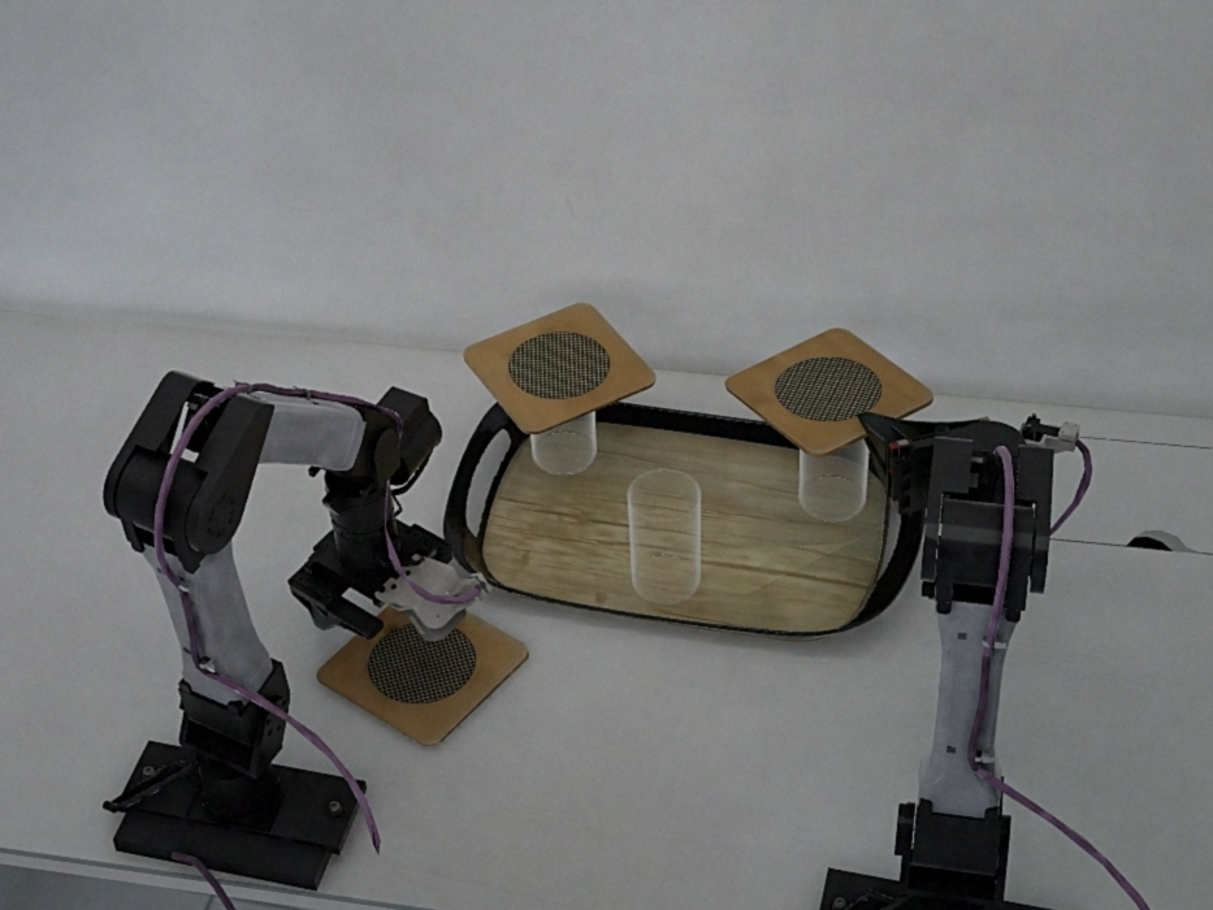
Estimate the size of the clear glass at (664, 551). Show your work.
True size ≈ 13.1 cm
Edge pixels: (664, 468), (664, 602)
Size in the image = 602 − 468 = 134 px
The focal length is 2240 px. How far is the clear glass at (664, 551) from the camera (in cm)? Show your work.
Distance = focal length × true size / size in the image = 2240 × 13.1 / 134 = 219.0 cm
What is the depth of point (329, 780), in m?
1.988
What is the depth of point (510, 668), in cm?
209.5
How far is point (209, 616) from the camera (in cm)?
180.5
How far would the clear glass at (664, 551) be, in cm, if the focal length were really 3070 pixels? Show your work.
Distance = focal length × true size / size in the image = 3070 × 13.1 / 134 = 300.1 cm
